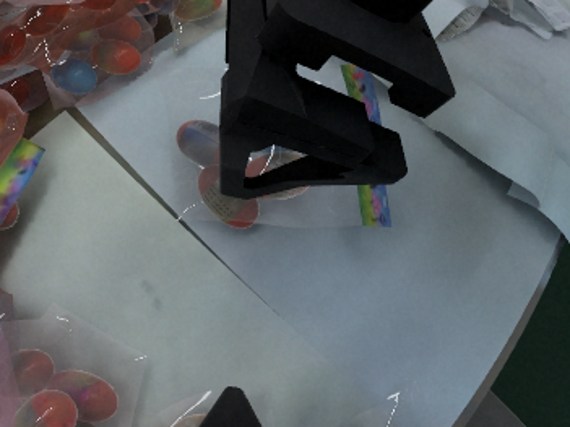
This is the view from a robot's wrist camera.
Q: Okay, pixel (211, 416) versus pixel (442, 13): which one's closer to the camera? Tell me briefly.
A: Pixel (211, 416) is closest.
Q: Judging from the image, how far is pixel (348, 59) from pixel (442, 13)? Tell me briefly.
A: Best guess: 0.346 m.
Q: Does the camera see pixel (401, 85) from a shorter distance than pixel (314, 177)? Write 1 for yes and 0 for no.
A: 1
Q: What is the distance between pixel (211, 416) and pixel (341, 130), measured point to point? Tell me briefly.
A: 0.084 m or so.
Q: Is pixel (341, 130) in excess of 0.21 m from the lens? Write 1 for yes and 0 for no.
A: 0
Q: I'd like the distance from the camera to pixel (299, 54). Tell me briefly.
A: About 0.101 m from the camera.
